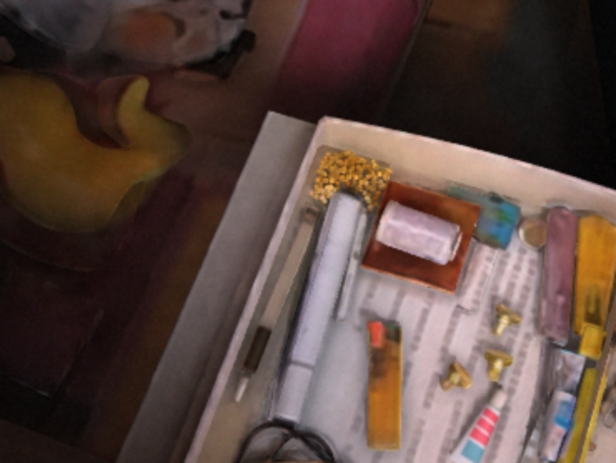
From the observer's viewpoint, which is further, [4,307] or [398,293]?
[4,307]

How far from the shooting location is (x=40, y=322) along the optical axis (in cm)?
95.0

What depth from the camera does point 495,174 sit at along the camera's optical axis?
0.64 metres

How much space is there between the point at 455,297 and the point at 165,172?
459 mm

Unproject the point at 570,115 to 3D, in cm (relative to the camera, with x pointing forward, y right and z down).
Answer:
(138.6, 36.0, -15.9)

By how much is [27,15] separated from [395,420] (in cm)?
64.3

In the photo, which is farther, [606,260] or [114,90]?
[114,90]

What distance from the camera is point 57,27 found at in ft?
3.46

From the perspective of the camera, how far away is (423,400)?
0.62 meters

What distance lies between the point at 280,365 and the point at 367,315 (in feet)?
0.21

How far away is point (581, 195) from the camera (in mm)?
627

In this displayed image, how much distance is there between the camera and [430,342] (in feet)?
2.06

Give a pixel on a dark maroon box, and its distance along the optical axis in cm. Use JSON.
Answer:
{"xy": [34, 355], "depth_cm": 94.0}

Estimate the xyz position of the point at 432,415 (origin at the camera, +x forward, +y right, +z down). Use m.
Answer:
(0.613, 0.075, 0.112)

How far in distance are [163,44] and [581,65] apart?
0.54m

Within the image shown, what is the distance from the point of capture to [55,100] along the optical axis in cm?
94.9

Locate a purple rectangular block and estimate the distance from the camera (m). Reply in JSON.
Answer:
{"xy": [560, 300], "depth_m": 0.615}

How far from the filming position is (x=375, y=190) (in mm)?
660

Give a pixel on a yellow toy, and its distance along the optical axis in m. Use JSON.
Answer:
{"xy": [64, 145], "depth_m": 0.937}

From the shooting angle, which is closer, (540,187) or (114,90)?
(540,187)
